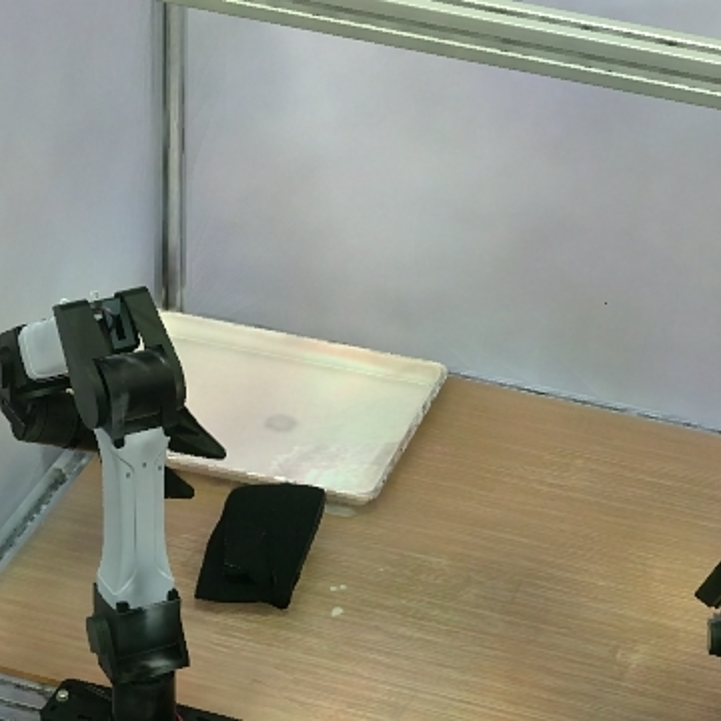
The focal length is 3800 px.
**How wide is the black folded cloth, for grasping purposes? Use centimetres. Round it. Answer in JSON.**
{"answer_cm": 11}

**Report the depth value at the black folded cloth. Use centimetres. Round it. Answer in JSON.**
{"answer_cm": 398}

